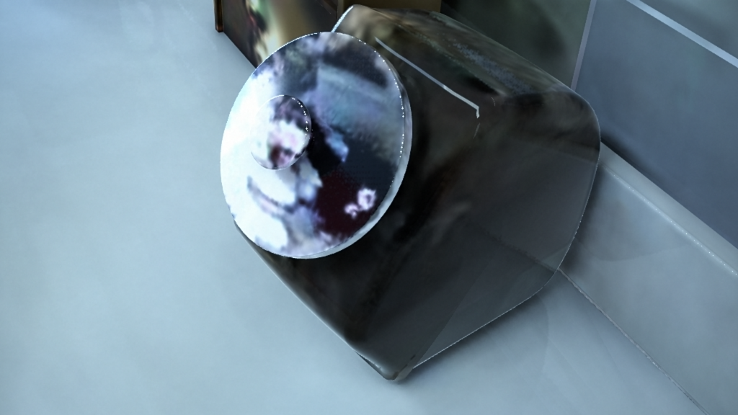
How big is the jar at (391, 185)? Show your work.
True size ≈ 19.1 cm
Endpoints: (294, 294), (513, 51)
Size in the image = √((513 - 294)² + (294 - 51)²) = 327 px
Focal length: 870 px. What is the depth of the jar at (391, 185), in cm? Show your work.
Distance from the camera = focal length · true size / size in the image = 870 · 19.1 / 327 = 50.8 cm
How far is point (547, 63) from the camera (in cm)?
60.4
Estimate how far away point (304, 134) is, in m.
0.443
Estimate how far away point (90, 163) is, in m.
0.699
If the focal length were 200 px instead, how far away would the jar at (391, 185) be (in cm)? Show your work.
Distance from the camera = focal length · true size / size in the image = 200 · 19.1 / 327 = 11.7 cm
